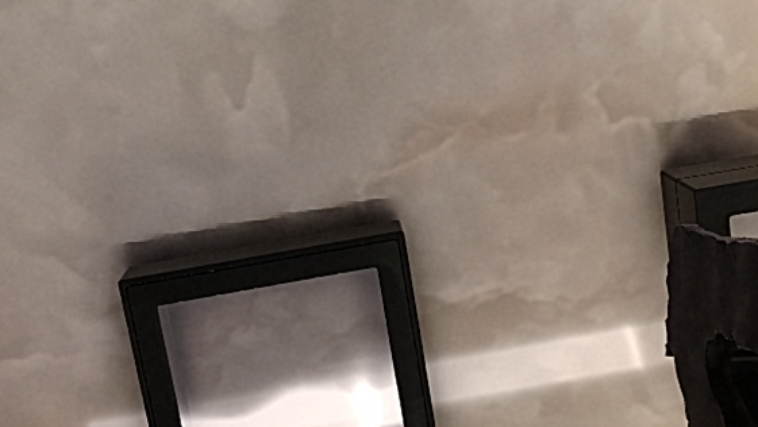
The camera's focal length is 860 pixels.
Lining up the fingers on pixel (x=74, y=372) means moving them 7.1 cm to the left and 7.6 cm down.
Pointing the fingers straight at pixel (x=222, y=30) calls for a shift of 3.1 cm to the left and 1.0 cm up.
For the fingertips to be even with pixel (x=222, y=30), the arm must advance 11.7 cm.
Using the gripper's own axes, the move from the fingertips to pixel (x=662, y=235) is 8.2 cm to the right, 4.4 cm down and 11.8 cm forward.
